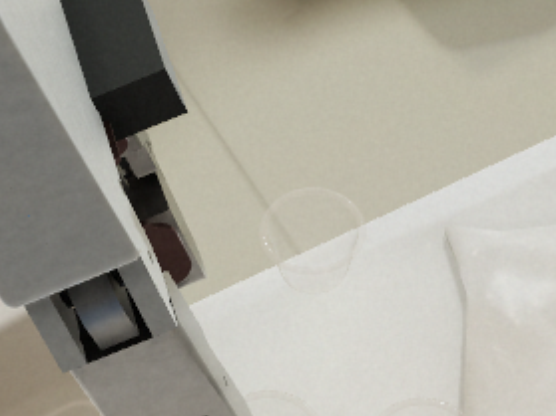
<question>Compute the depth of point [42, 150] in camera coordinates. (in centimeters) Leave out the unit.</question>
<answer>61.4</answer>
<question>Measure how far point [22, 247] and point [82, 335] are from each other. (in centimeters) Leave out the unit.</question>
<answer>7.5</answer>
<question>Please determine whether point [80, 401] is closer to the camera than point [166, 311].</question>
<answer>No.</answer>
